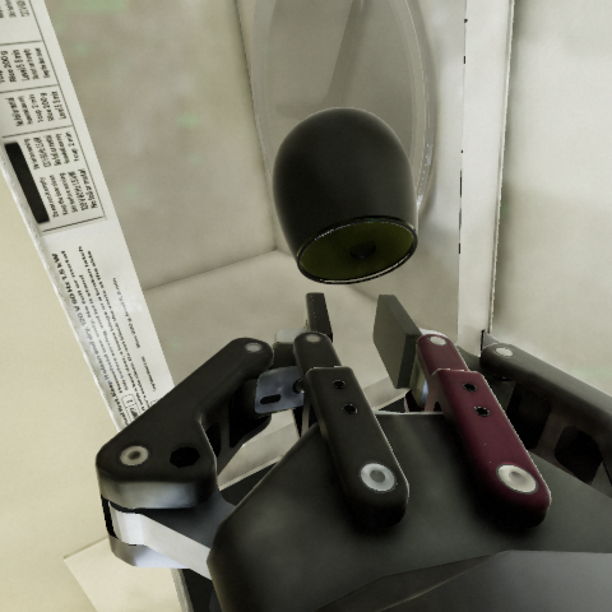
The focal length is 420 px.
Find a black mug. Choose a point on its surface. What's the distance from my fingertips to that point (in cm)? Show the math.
Where the fingertips would meet: pixel (347, 314), depth ≈ 17.5 cm
Black mug: pixel (348, 193), depth ≈ 26.0 cm
Forward = object depth − fingertip depth = 26.0 − 17.5 = 8.5 cm
Right of the fingertips ≈ 1.2 cm
Down from the fingertips ≈ -7.3 cm
Distance = √(forward² + right² + down²) = √(8.5² + 1.2² + (-7.3)²) = 11.3 cm
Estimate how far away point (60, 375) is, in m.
0.714
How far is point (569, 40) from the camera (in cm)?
24.8
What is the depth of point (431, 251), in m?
0.335
